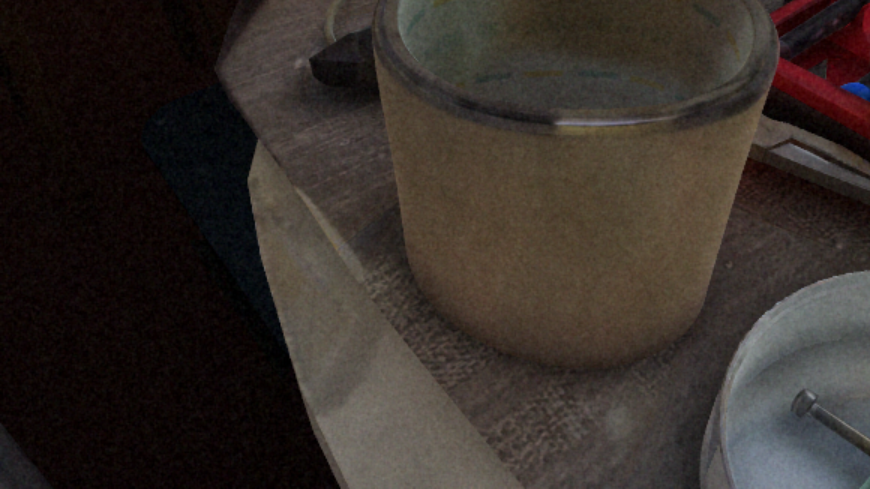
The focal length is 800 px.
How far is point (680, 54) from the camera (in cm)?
21.0
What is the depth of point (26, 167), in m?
1.37
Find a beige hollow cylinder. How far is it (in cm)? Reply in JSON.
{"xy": [635, 135], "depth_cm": 14.5}
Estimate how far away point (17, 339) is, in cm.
112.1
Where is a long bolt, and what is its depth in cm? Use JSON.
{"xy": [827, 417], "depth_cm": 18.2}
